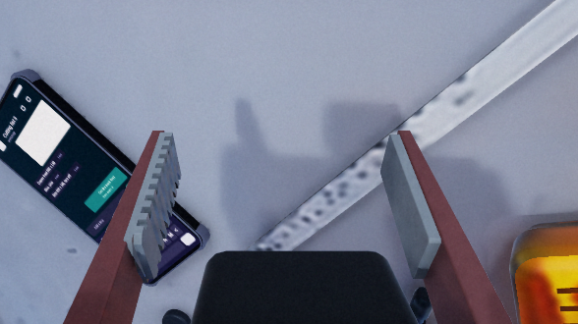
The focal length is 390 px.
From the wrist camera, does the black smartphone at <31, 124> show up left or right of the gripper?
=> left
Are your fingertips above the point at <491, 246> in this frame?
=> yes
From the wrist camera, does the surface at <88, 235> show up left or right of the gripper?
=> left
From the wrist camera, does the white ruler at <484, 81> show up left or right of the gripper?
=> right
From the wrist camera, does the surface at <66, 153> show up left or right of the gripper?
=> left
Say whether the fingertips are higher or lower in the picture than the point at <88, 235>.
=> higher
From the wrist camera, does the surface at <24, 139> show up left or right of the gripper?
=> left
